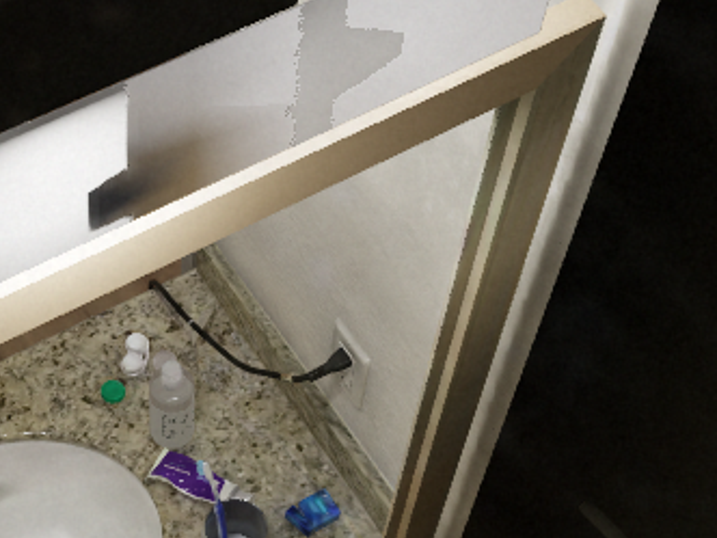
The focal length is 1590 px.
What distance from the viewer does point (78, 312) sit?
3.131 metres

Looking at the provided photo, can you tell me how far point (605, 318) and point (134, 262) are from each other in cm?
90.7

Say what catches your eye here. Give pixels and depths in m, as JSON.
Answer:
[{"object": "clear bottle", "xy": [163, 407], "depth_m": 1.965}, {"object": "blue floss box", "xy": [305, 513], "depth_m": 2.008}]

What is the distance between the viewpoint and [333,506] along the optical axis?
2.017 meters

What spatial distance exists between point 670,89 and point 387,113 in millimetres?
546

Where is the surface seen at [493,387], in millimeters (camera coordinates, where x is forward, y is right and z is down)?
(1607, 135, 119)

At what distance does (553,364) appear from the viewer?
6.331 feet

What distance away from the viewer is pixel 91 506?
2.108m

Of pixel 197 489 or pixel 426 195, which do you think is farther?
pixel 197 489

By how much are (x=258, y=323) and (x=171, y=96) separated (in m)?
1.217

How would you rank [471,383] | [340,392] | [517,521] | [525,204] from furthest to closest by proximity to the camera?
[517,521], [340,392], [471,383], [525,204]

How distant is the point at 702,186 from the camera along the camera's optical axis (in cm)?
154.1

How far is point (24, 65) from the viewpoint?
792 mm

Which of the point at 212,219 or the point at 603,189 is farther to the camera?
the point at 603,189

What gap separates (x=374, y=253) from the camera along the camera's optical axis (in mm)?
1715

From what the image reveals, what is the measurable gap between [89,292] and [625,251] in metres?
0.842

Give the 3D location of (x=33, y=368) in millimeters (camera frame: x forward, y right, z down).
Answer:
(2107, -436, 133)

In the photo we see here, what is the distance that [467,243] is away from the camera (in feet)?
4.203
